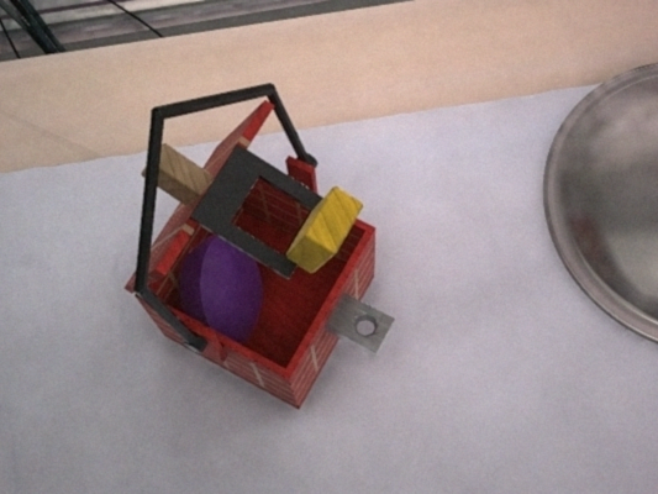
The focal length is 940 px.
Q1. Depth reading at the red basket at column 230, row 203?
A1. 12.1 inches

Q2. distance from camera to pixel column 129, row 79?
A2. 19.5 inches

Q3. Which one's nearer, pixel column 121, row 440 or pixel column 146, row 57?
A3. Pixel column 121, row 440

